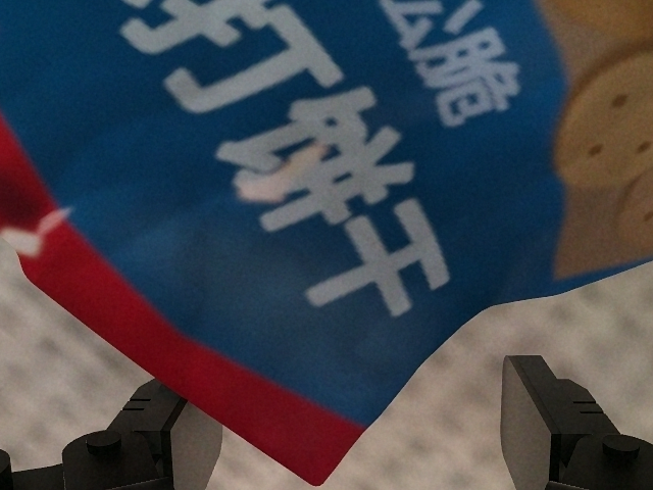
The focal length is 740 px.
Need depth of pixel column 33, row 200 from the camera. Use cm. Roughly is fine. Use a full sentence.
From the viewpoint of this photo, pixel column 33, row 200 is 13 centimetres away.

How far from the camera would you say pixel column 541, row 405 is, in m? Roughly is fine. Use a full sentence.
Measured from the camera, pixel column 541, row 405 is 0.12 metres away.

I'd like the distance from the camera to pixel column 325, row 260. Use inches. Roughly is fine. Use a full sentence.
The depth of pixel column 325, row 260 is 5 inches.

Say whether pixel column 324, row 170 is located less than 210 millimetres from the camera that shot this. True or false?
True

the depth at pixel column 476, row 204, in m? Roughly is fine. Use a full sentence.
Pixel column 476, row 204 has a depth from the camera of 0.11 metres.

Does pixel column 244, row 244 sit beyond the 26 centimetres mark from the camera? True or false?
False

